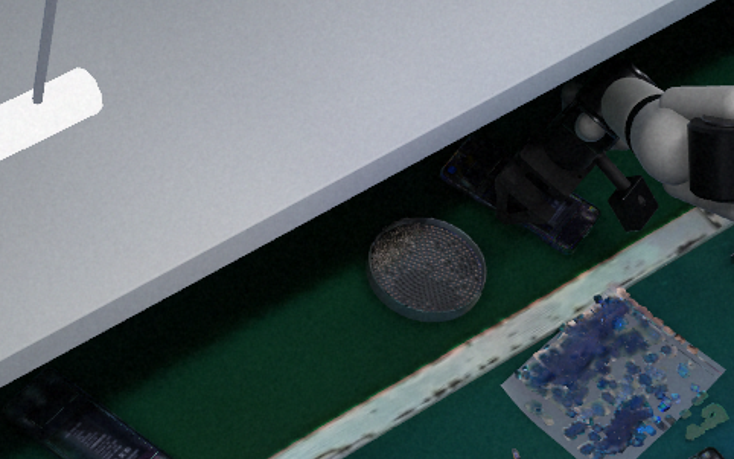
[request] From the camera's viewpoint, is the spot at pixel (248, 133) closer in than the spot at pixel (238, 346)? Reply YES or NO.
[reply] YES.
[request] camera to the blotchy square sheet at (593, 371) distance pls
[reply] 2.88 m.
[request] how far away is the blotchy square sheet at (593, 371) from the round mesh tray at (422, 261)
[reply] 0.20 m.
